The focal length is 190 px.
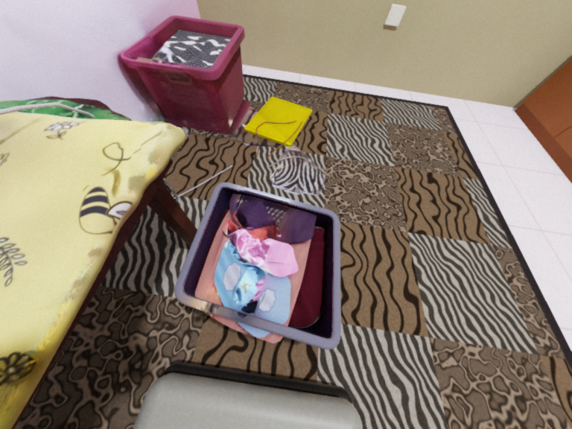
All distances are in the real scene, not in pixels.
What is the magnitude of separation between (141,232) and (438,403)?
115.1 centimetres

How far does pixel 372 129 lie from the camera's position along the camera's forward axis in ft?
3.956

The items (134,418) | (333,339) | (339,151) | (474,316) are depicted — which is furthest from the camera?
(339,151)

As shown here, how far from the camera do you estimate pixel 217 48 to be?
976 mm

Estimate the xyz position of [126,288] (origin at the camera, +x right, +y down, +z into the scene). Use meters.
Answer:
(-0.544, 0.253, 0.656)

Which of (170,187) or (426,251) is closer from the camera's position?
(170,187)

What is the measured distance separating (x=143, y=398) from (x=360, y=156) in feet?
4.194

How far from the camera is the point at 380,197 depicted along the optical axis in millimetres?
941

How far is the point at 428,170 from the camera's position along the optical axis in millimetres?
1065

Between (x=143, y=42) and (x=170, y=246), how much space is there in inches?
35.75

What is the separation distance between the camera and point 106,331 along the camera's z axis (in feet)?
1.945

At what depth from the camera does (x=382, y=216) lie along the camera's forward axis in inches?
34.94

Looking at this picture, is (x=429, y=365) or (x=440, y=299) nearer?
(x=429, y=365)

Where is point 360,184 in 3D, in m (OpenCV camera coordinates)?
(0.376, -0.153, 0.974)

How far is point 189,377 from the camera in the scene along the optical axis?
17.11 inches

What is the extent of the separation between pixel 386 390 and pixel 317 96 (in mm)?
1562

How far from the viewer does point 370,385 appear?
1.900 feet
